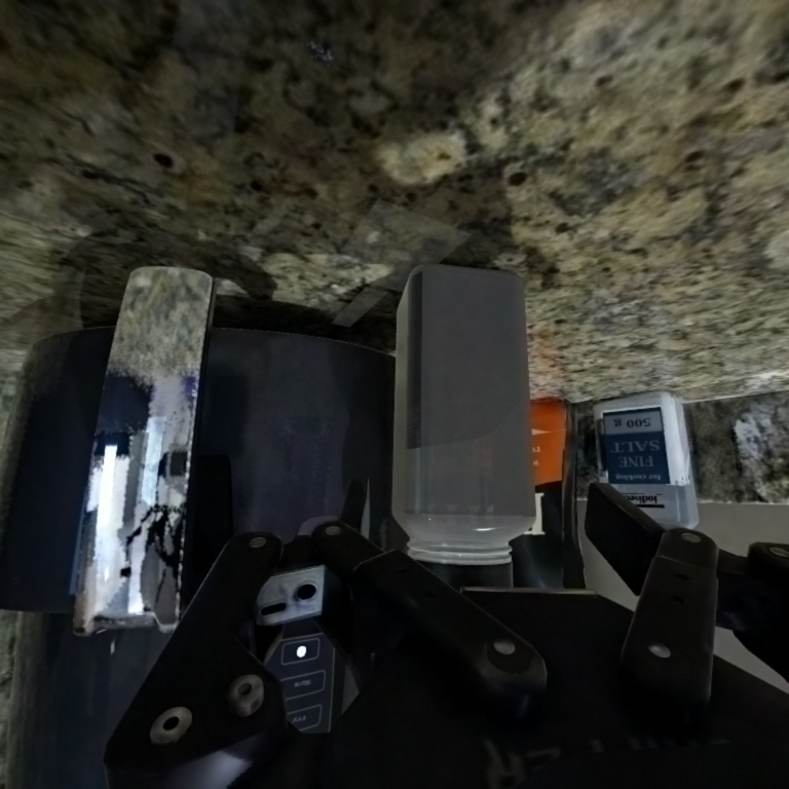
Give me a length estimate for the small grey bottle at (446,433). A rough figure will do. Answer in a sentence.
In the real world, the longest dimension of the small grey bottle at (446,433) is about 13cm.
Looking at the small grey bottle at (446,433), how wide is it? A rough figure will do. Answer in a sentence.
Side to side, the width of the small grey bottle at (446,433) is about 7cm.
